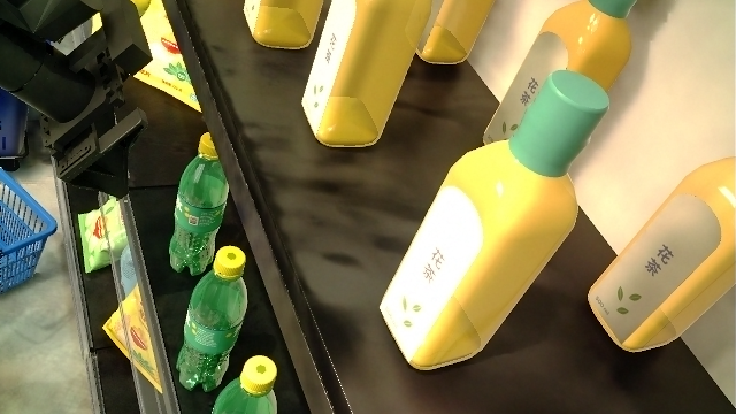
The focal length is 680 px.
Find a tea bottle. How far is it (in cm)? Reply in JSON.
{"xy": [688, 261], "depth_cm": 42.7}
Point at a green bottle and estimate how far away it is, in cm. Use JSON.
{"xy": [225, 284], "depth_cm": 70.3}
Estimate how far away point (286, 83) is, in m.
0.593
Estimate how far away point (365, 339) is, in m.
0.425
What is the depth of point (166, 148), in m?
1.108
